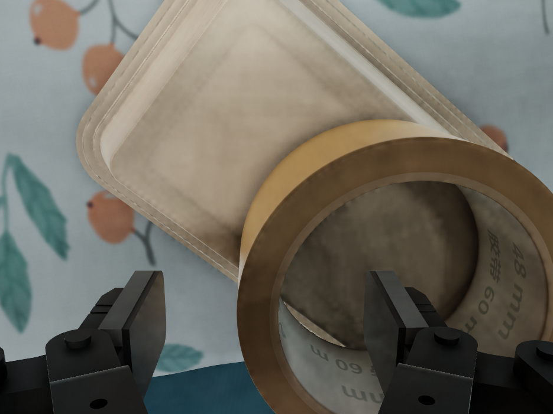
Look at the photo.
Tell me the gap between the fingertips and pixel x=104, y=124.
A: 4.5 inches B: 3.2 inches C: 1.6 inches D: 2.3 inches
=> A: 4.5 inches
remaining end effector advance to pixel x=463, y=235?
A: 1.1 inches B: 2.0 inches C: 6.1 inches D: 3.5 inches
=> B: 2.0 inches
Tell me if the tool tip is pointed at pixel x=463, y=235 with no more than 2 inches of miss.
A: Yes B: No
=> B: No
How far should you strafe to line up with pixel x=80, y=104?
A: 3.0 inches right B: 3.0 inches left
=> B: 3.0 inches left
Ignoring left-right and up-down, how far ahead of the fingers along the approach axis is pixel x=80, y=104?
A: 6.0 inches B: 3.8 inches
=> B: 3.8 inches
